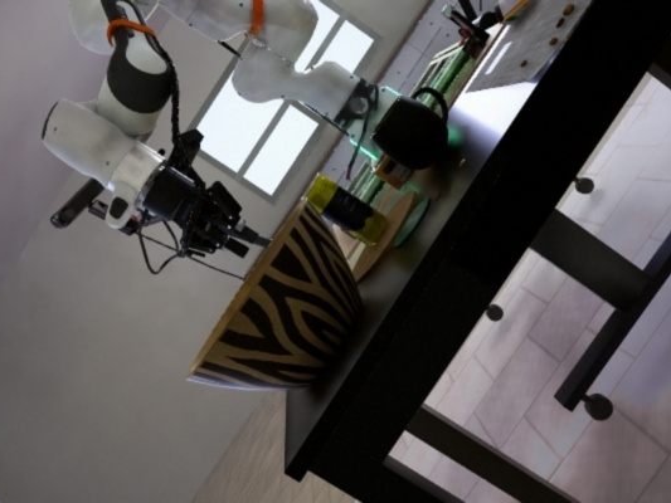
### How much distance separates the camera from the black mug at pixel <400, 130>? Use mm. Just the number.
1130

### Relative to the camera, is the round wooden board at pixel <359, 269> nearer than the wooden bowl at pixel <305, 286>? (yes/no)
No.

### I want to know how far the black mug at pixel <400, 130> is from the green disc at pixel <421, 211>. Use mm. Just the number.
179

